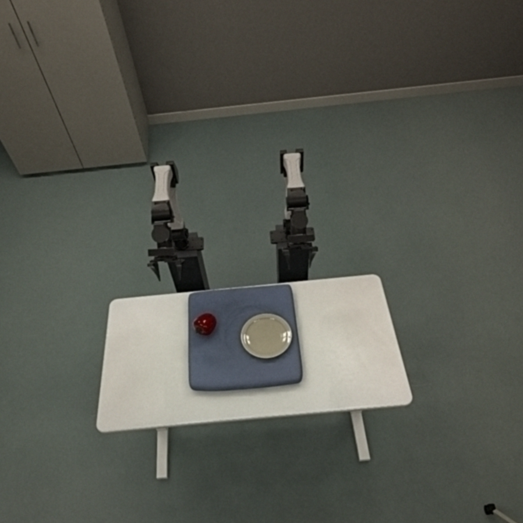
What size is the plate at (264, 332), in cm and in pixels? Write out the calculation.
Real size ≈ 19.5 cm
Edges: (241, 336), (291, 336)
Size in pixels = 291 − 241 = 50 px
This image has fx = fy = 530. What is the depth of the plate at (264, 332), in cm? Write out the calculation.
Depth = focal length × real size / size in pixels = 530 × 19.5 / 50 = 206.7 cm
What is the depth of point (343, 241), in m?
3.250
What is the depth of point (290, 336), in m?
2.015
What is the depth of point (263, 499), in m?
2.467
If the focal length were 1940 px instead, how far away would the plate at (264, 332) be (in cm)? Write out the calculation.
Depth = focal length × real size / size in pixels = 1940 × 19.5 / 50 = 756.6 cm
